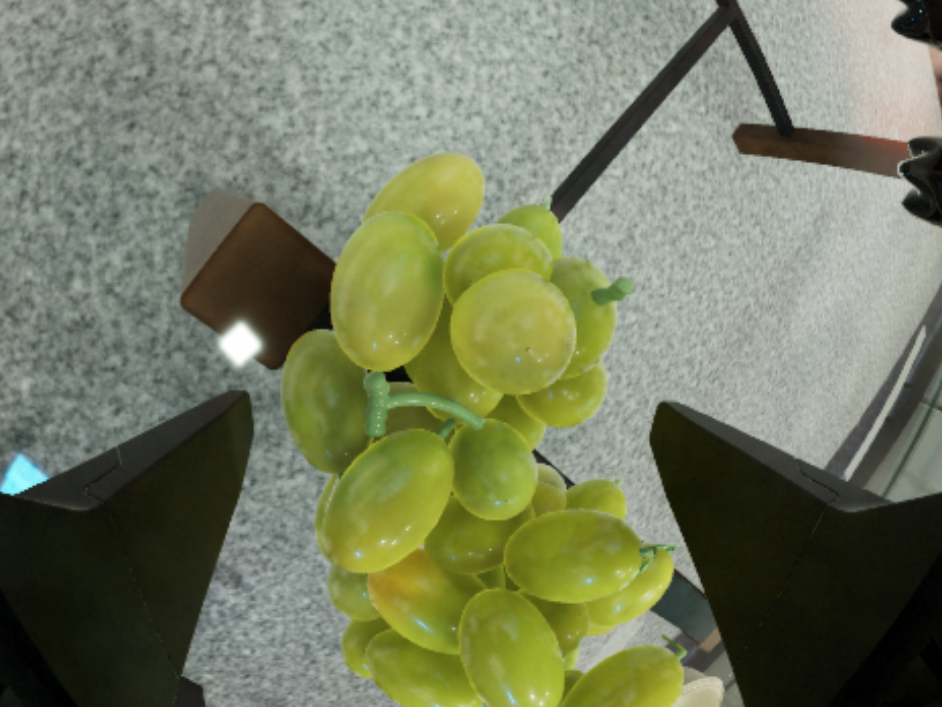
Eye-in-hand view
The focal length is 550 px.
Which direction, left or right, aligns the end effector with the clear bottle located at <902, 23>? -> The clear bottle located at <902, 23>? right.
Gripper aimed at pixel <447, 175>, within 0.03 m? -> no
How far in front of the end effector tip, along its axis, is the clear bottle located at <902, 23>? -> It's 0.149 m.
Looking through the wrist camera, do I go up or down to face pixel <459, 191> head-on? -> Up, in the image.
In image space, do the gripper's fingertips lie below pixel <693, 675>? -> No.
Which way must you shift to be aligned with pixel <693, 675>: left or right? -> For pixel <693, 675>, it's right.
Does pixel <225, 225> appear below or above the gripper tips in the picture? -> Pixel <225, 225> appears above the gripper tips in the picture.
